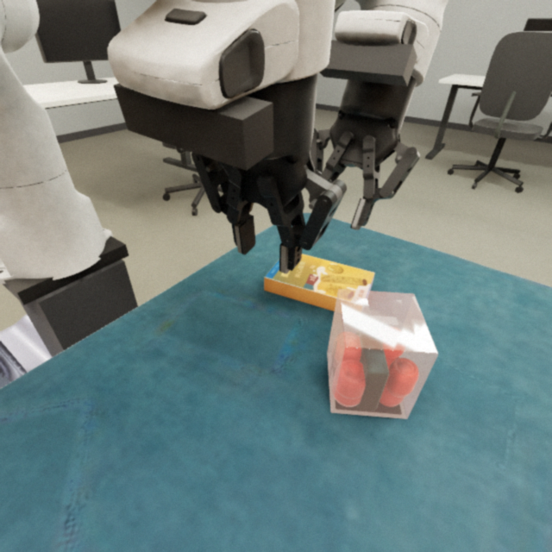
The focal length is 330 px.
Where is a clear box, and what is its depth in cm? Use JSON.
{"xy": [390, 333], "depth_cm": 30.6}
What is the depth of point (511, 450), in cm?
32.7
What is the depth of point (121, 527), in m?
0.269
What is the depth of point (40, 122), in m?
0.424
